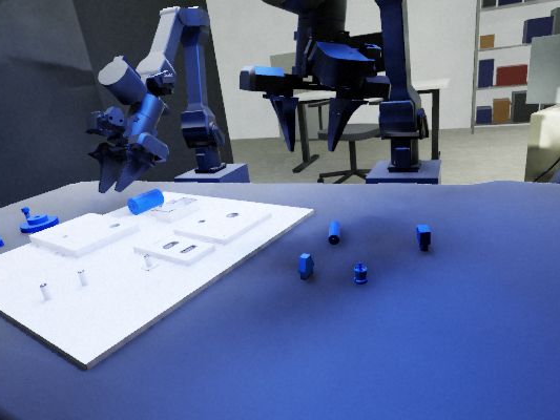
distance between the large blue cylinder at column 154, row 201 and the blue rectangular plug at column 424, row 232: 49.2 centimeters.
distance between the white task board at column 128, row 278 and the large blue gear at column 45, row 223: 35.9 centimeters.
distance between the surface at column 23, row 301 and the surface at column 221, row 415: 31.6 centimeters.
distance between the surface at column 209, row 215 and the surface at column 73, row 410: 36.5 centimeters.
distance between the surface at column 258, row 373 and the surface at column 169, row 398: 6.9 centimeters.
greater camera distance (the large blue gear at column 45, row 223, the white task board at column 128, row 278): The large blue gear.
